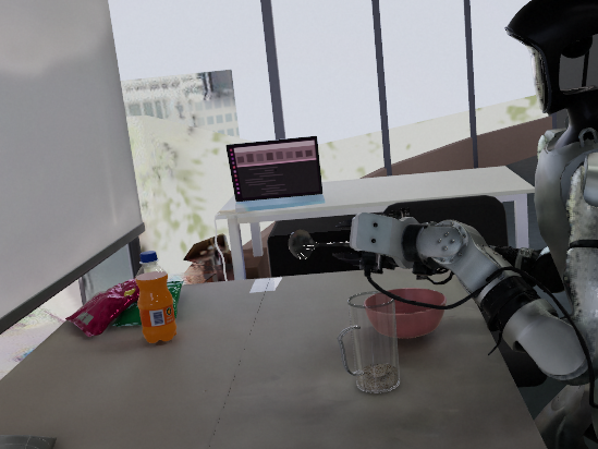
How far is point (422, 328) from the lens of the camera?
3.865 feet

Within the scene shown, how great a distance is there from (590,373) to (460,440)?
7.39 inches

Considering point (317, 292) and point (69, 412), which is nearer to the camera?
point (69, 412)

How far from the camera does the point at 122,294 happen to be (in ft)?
4.878

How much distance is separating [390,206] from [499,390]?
1.466m

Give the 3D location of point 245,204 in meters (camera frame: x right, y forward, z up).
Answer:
(-0.206, 2.923, 0.077)

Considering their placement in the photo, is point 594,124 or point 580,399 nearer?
point 594,124

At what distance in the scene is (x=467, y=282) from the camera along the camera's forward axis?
890 mm

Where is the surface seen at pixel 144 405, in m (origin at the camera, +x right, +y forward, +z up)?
(-0.219, 1.069, -0.256)

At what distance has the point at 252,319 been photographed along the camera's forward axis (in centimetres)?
138.9

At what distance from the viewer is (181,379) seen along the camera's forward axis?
114.8 centimetres

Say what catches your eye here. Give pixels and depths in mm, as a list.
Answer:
- silver spoon (302, 249): 1085 mm
- orange drink bottle (158, 316): 1300 mm
- glass mug (373, 348): 1015 mm
- pink snack bag (127, 292): 1490 mm

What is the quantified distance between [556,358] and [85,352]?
2.699 ft

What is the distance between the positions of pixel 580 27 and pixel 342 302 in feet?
2.302

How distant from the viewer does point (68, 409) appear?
1.085 m

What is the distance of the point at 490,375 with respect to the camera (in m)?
1.050

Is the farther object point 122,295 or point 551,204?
point 122,295

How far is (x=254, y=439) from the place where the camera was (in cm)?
93.8
